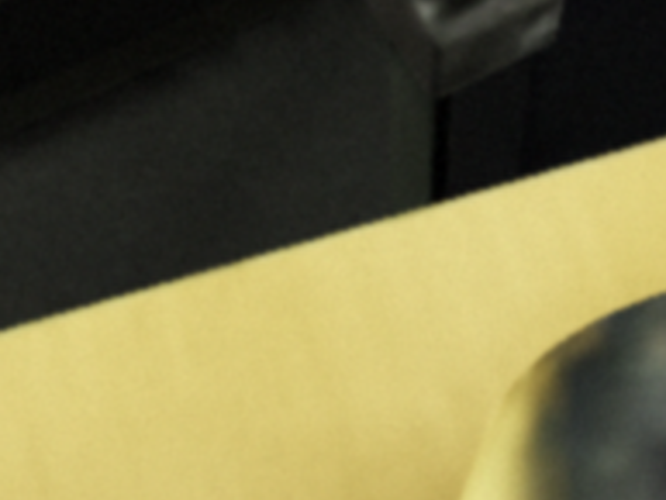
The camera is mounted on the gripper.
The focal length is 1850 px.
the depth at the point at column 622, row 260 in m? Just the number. 0.212
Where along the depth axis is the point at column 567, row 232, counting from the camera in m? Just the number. 0.214
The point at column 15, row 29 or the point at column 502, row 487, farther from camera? point at column 15, row 29
